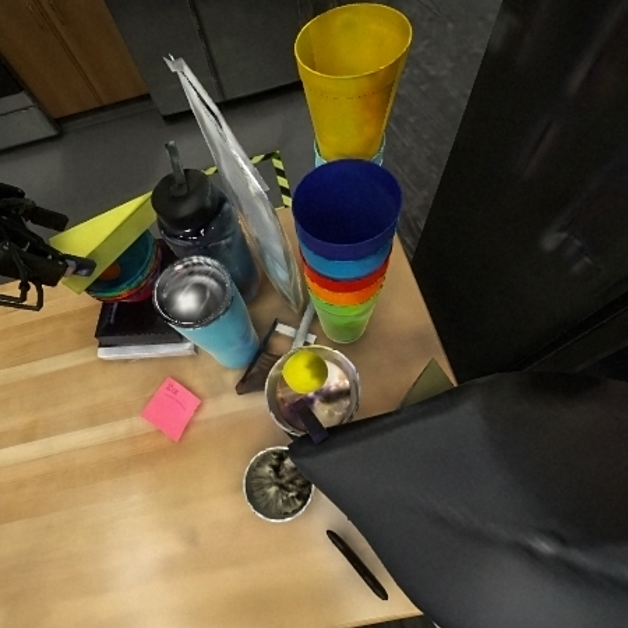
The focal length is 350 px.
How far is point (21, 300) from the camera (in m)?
0.289
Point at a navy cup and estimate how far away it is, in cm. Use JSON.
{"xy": [355, 196], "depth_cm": 33.5}
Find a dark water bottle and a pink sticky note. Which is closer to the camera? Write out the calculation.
Dark water bottle: pixel (182, 219), depth ≈ 37.9 cm
Pink sticky note: pixel (175, 416), depth ≈ 50.9 cm
Depths: 37.9 < 50.9
Closer: dark water bottle
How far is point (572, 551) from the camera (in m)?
0.243
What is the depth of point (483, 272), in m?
0.775
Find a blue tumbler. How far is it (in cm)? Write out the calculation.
Position in the image: (222, 324)
Edge pixels: (188, 339), (234, 281)
Apparent size = sqrt((234 - 188)^2 + (339 - 281)^2) = 74 px
Real size ≈ 8.3 cm
Distance = focal length * real size / apparent size = 350 * 8.3 / 74 = 39.3 cm
